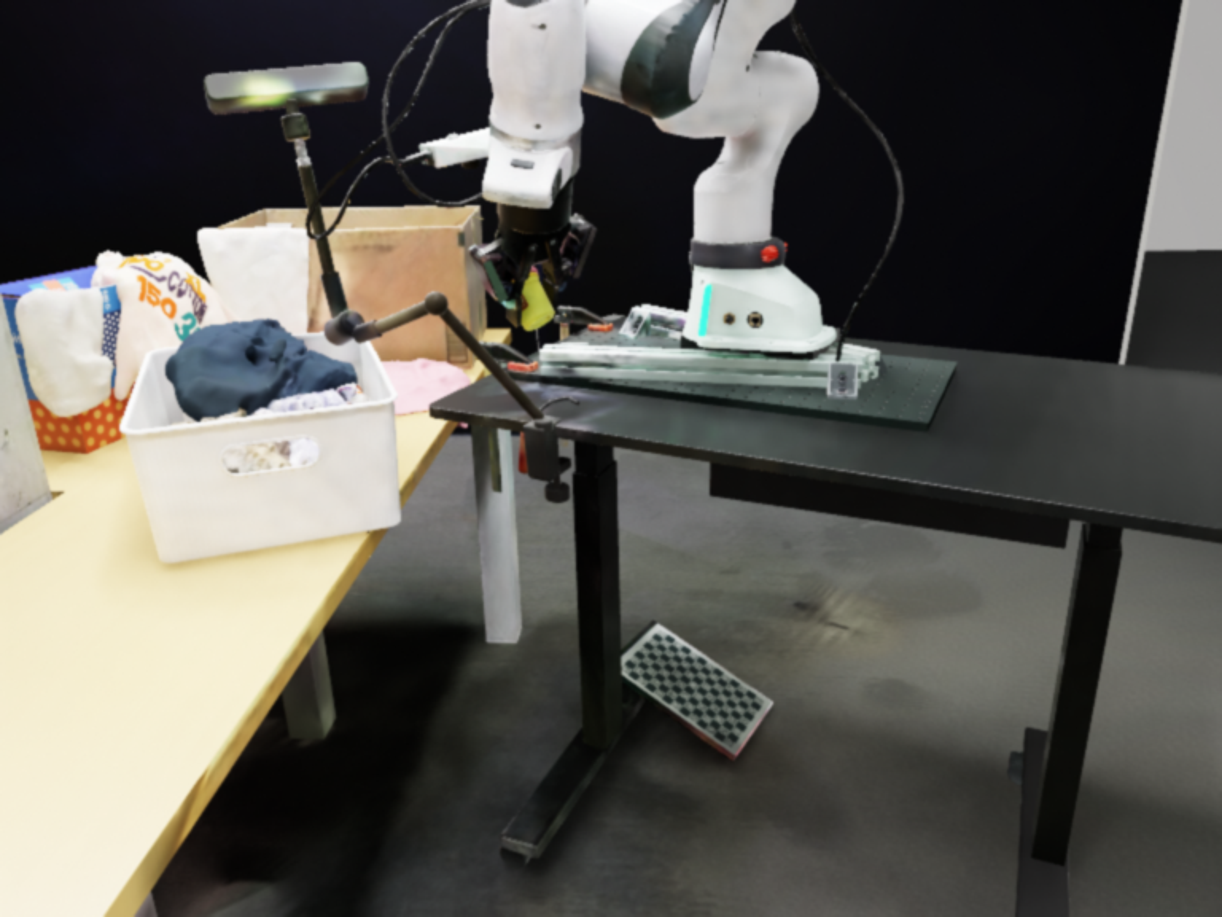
Quick question, how long is the white cloth seen at column 42, row 322, in meters? Answer in JSON.
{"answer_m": 0.17}
Which is closer: the white cloth seen at column 42, row 322, the chequered board seen at column 654, row 677? Answer in JSON.
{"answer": "white cloth"}
Where along the depth axis is the dark navy cloth seen at column 218, row 352, counting from the camera, in meters? Answer in JSON.
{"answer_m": 1.24}
